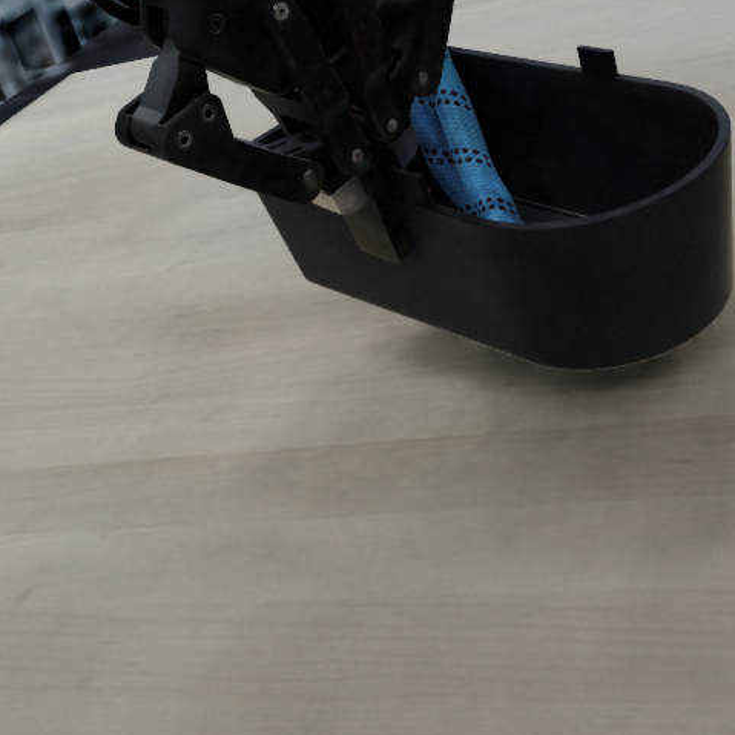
Operator: Guess how far the point at (313,32) is from the lens. Roughly is fine. Spell it out.
Robot: Forty-three centimetres
Operator: Guess how far the point at (189,100) is from the lens. Roughly is fine. Spell it out.
Robot: Forty-two centimetres
Operator: Guess how far the point at (109,697) is from the lens. Roughly is fine. Spell it out.
Robot: Forty-two centimetres
